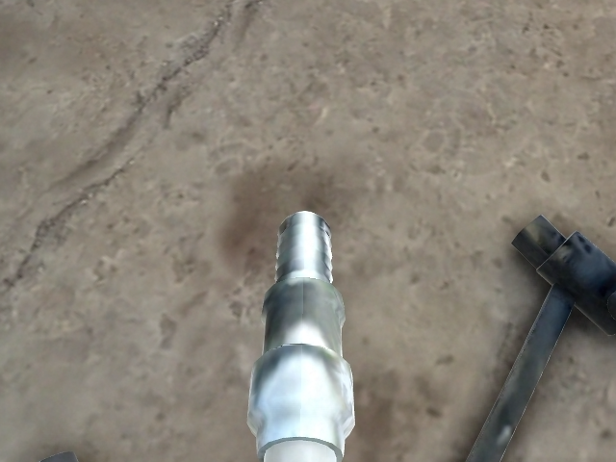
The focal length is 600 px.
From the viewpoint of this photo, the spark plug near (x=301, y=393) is 8.9 cm away.
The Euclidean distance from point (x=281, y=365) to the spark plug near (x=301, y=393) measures 0.6 cm.
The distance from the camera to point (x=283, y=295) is 10.5 cm.
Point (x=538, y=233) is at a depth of 24.8 cm.
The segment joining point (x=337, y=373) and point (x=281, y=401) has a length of 1.0 cm.
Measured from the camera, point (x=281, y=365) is 9.3 cm away.
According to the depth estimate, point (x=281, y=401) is 8.9 cm from the camera.
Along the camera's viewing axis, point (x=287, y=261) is 11.4 cm out.
